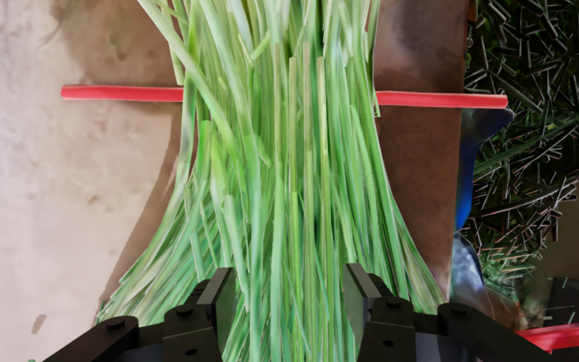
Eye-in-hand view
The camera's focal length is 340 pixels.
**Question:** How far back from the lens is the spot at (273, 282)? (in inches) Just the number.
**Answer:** 8.6

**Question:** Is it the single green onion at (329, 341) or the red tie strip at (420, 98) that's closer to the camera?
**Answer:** single green onion

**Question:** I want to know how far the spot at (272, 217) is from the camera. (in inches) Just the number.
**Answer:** 9.1

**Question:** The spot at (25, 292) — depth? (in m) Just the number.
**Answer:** 0.296

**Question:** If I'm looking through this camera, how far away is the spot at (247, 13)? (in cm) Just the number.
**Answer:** 20.5

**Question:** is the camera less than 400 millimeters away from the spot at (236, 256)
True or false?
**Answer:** true

